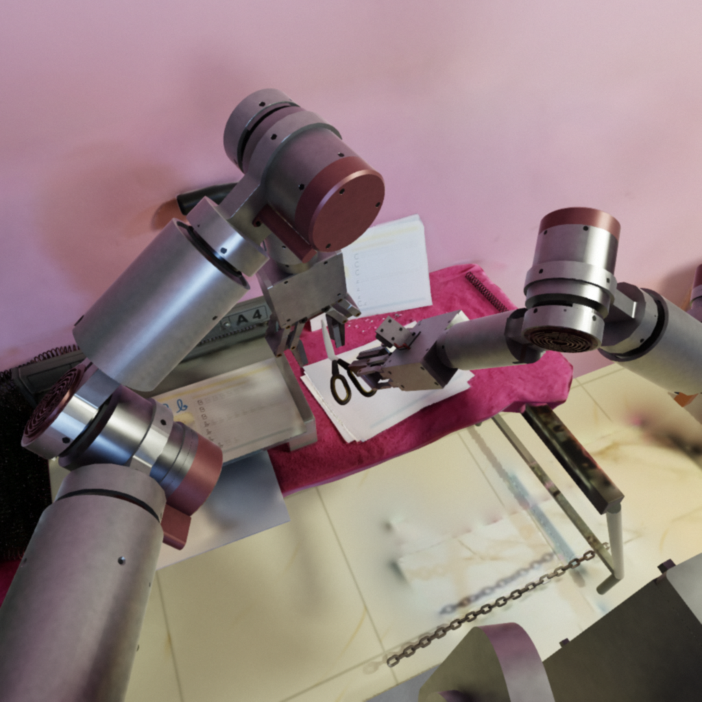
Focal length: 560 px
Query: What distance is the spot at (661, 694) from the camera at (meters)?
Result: around 0.217 m
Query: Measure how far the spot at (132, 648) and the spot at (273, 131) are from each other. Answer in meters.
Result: around 0.328 m
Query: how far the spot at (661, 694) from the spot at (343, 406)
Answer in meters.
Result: around 0.680 m
